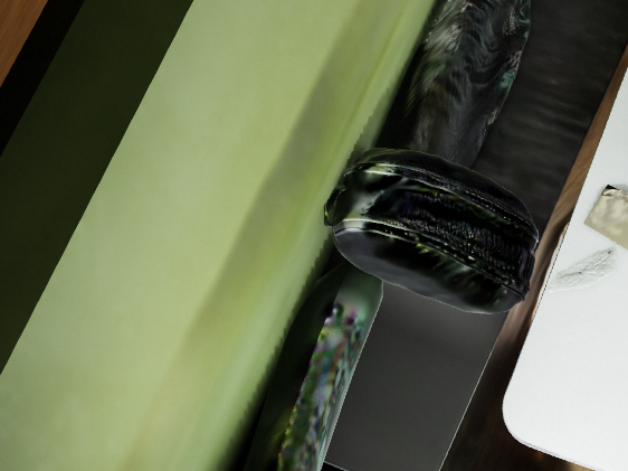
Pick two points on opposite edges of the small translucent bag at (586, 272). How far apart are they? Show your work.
Actual size ~ 19.7 cm
Endpoints: (549, 293), (615, 256)
Apparent size = sqrt((615 - 549)**2 + (293 - 256)**2) = 76 px
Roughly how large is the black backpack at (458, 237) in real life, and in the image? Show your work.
Actual size ~ 57.7 cm
Endpoints: (334, 188), (533, 267)
Apparent size = sqrt((533 - 334)**2 + (267 - 188)**2) = 214 px
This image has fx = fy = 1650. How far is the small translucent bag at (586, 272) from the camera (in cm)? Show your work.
Depth = focal length * actual size / apparent size = 1650 * 19.7 / 76 = 427.7 cm
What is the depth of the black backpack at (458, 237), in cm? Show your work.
Depth = focal length * actual size / apparent size = 1650 * 57.7 / 214 = 444.9 cm
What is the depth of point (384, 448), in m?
4.344
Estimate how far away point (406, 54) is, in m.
4.454
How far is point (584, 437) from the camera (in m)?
4.152
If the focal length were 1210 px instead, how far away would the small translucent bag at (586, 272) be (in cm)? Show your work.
Depth = focal length * actual size / apparent size = 1210 * 19.7 / 76 = 313.6 cm
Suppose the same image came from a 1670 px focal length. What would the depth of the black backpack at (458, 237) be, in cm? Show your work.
Depth = focal length * actual size / apparent size = 1670 * 57.7 / 214 = 450.3 cm
